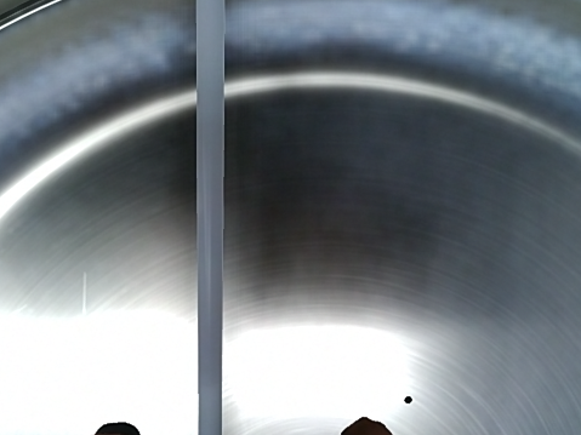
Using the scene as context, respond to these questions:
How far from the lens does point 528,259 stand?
0.16 m

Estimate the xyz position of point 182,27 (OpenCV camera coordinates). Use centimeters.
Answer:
(-2.1, -3.6, 13.9)

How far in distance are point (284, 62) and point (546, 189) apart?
0.06m

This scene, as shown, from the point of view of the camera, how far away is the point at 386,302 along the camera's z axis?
0.16 meters

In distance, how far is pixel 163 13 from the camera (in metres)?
0.14

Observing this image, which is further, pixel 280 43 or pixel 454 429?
pixel 454 429

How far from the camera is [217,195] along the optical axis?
13.5 centimetres

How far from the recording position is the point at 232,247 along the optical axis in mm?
155

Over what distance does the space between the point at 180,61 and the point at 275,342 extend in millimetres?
63

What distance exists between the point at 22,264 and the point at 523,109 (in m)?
0.11

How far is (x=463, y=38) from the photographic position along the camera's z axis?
144mm

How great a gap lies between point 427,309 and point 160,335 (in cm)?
5.8

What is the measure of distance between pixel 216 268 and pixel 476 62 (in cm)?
6.6

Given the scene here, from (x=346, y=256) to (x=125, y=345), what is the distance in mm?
52

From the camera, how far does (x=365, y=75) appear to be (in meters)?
0.15

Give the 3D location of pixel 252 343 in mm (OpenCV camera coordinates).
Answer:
(-8, 28, 159)

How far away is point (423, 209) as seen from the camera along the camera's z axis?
155 millimetres

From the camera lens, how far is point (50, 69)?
0.14 m

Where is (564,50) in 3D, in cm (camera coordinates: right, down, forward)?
(5.3, -3.2, 14.2)
